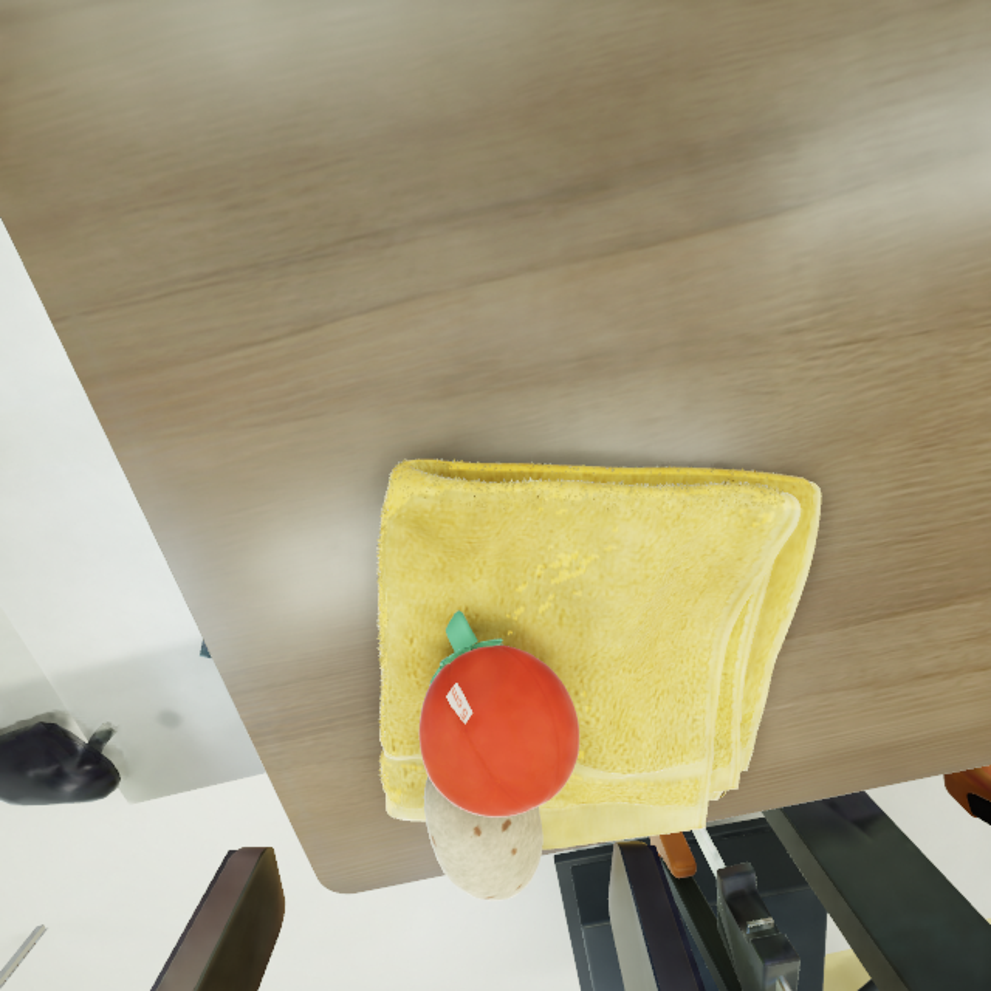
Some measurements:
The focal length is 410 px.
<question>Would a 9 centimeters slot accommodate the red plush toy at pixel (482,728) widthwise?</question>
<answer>Yes</answer>
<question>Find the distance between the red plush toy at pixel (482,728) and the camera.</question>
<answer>About 11.9 centimeters</answer>
